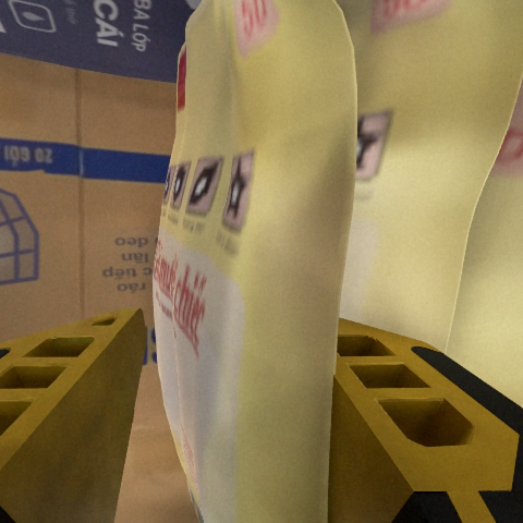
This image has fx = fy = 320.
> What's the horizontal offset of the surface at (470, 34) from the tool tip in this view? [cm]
5.7 cm right.
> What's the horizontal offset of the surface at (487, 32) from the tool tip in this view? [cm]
5.9 cm right.
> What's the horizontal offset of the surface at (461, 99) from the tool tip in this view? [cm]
5.6 cm right.
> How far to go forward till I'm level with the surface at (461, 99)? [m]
Approx. 0.006 m.
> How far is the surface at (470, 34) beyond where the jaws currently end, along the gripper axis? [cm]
Approx. 1.3 cm.
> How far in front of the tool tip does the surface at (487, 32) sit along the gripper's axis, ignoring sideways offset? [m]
Approx. 0.011 m.
